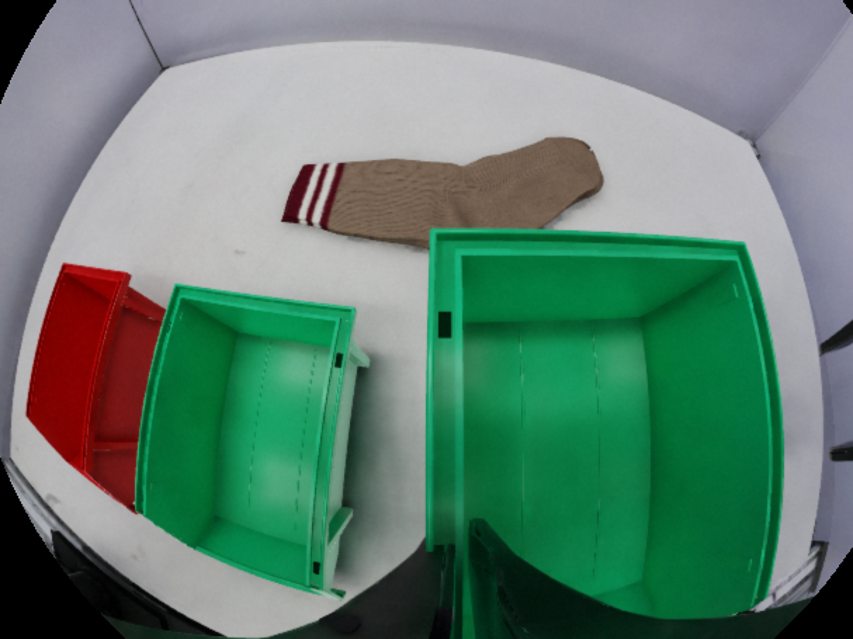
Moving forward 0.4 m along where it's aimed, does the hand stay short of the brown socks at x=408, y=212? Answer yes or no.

No.

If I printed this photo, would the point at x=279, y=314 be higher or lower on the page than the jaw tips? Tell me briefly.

In the photo, the point at x=279, y=314 appears higher than the jaw tips.

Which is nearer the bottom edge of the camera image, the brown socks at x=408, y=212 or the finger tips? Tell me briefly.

The finger tips are nearer the bottom of the camera image than the brown socks at x=408, y=212.

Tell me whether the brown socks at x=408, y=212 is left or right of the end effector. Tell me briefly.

Left, judging by the image.

